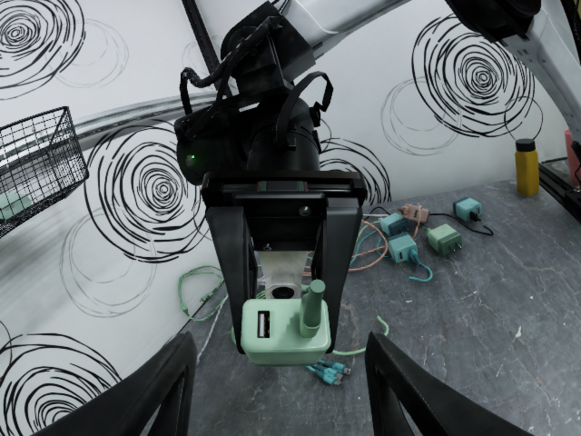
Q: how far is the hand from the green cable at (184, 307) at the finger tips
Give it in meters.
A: 0.436
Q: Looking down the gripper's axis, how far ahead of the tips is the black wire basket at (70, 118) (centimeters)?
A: 15.8
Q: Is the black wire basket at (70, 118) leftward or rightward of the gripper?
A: left
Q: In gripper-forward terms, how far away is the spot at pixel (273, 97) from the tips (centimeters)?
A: 17.3
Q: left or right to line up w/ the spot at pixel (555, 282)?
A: right
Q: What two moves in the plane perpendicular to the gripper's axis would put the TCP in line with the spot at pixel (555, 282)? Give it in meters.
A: right 0.329, down 0.062
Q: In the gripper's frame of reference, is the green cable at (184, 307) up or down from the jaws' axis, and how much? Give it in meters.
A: down 0.264
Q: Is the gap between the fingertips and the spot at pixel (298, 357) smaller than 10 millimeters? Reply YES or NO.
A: NO
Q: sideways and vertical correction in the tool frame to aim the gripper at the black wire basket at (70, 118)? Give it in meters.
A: left 0.227, up 0.106
